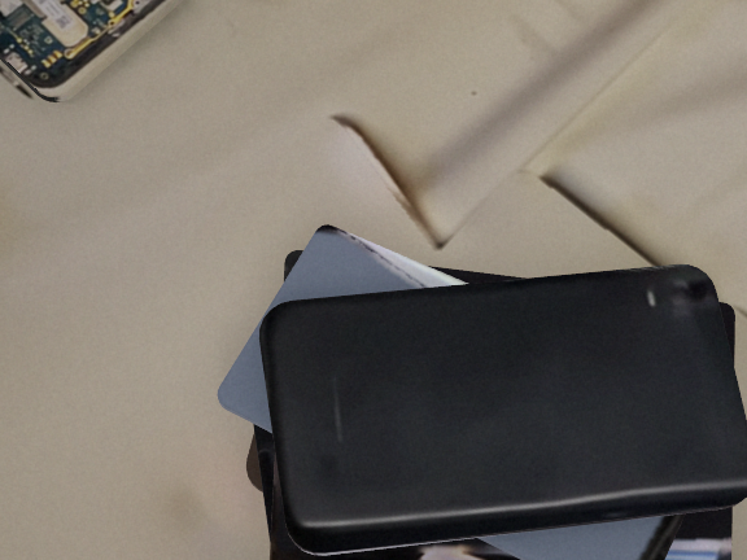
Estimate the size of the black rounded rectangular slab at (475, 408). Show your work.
Real size: about 13.1 cm
Edges: (272, 432), (736, 378)
Size in the image = sqrt((736 - 272)^2 + (432 - 378)^2) = 467 px
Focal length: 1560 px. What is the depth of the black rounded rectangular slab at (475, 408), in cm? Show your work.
Depth = focal length * real size / size in the image = 1560 * 13.1 / 467 = 43.8 cm
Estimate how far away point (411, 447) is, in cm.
43.1
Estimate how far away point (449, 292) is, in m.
0.45
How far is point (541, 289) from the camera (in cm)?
44.8
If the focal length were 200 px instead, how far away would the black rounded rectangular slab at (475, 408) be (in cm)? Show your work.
Depth = focal length * real size / size in the image = 200 * 13.1 / 467 = 5.6 cm
